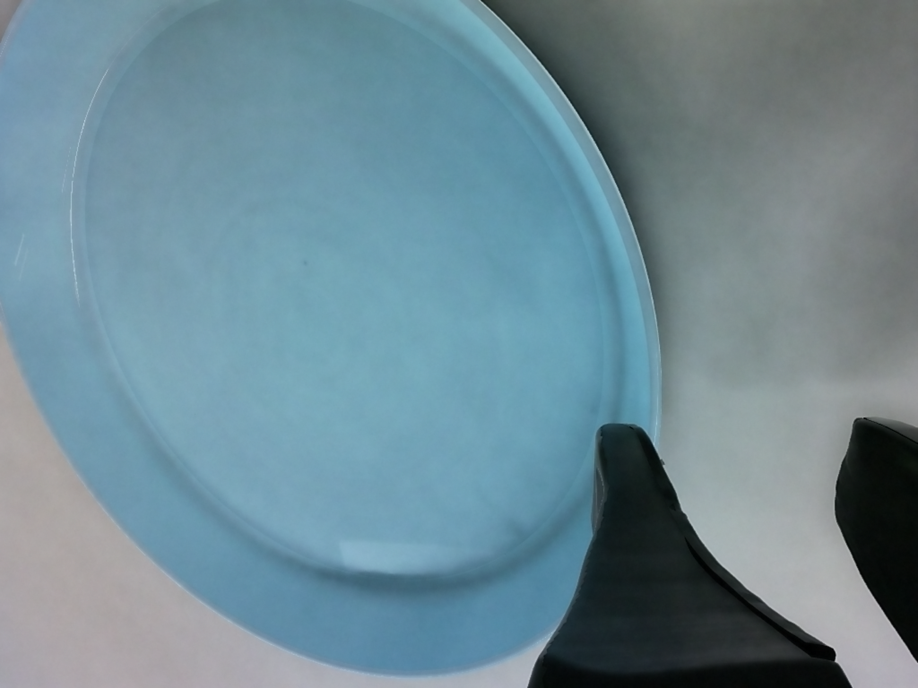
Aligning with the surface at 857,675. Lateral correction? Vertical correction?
right 3.9 cm / down 6.1 cm
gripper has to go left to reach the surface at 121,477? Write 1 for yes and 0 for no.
1
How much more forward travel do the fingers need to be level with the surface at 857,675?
around 1.4 cm
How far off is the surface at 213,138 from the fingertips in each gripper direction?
left 10.5 cm / up 4.3 cm / forward 7.8 cm
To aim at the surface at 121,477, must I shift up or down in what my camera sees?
down
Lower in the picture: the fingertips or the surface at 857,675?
the surface at 857,675
